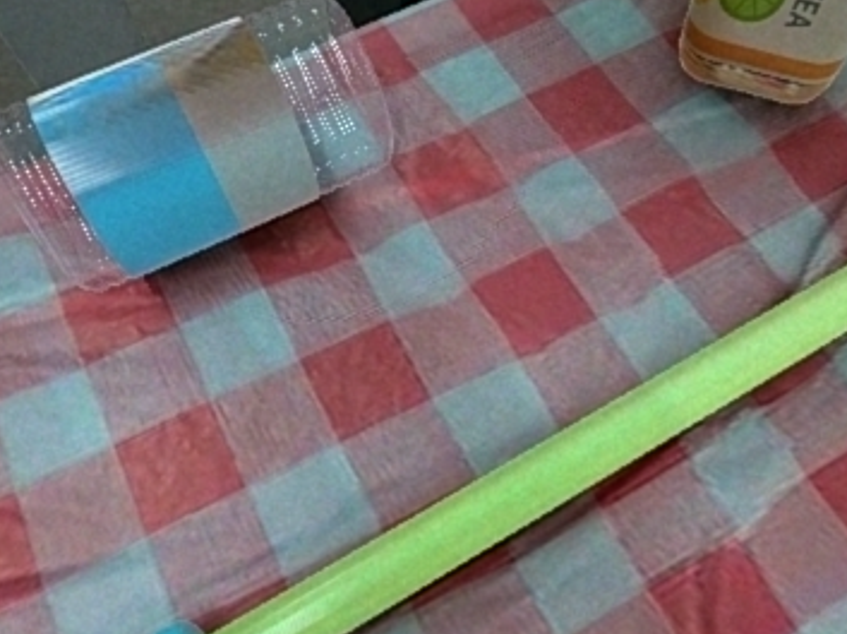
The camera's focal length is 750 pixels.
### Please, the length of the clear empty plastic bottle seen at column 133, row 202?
4.2 inches

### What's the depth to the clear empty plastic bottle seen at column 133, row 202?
8.4 inches

